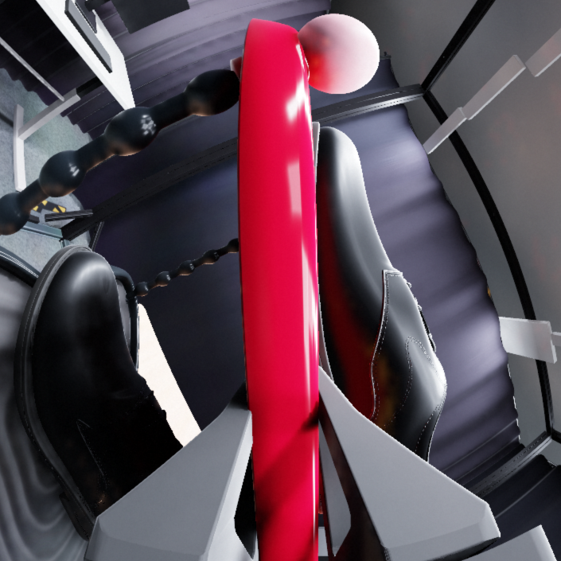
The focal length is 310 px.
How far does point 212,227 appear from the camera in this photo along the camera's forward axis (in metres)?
1.74

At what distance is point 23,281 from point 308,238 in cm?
21.1

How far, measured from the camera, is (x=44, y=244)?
4.258 feet

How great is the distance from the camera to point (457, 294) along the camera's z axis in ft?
5.44

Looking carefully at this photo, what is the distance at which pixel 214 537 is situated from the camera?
0.106ft

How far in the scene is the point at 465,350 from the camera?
5.463 ft

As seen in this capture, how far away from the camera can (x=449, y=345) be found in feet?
5.41

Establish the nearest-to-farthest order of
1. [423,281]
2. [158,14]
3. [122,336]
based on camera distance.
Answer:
[122,336] < [158,14] < [423,281]

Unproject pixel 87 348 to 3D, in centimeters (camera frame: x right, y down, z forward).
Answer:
(-12.8, 4.6, 17.3)

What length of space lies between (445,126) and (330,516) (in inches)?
75.34

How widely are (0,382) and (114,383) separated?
8.5 cm

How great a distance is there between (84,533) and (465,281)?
2030 mm

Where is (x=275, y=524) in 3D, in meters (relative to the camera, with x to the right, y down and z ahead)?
(-0.002, 0.070, 0.069)

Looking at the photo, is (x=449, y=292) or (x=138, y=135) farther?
(x=449, y=292)

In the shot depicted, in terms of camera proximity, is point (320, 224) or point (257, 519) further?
point (320, 224)

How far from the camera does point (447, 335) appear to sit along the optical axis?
1.66 meters

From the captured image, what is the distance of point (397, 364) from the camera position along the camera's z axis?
0.529ft

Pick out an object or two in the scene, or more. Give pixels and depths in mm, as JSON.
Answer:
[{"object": "black shoe", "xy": [77, 290], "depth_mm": 175}]
